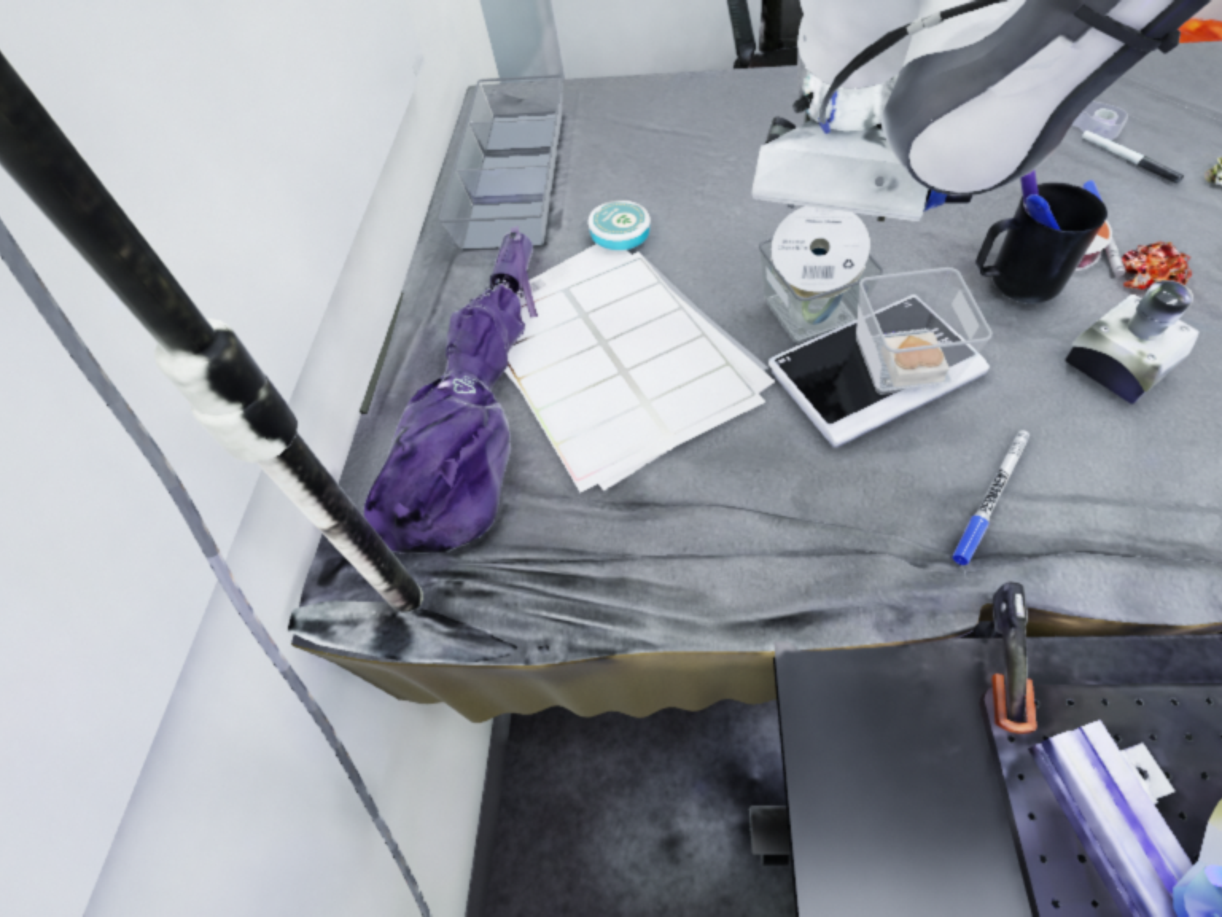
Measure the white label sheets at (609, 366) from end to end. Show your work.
Physical span ≈ 21.0 cm
Edge pixels: (530, 406), (696, 323)
Apparent span = √((696 − 530)² + (406 − 323)²) = 186 px
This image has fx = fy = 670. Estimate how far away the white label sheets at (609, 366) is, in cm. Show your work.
Distance from the camera = focal length × physical span ÷ apparent span = 670 × 21.0 ÷ 186 = 75.6 cm
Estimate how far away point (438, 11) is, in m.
0.97
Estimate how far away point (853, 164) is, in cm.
51.4
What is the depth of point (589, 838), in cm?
112.4
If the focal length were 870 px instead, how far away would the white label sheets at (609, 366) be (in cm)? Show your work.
Distance from the camera = focal length × physical span ÷ apparent span = 870 × 21.0 ÷ 186 = 98.2 cm
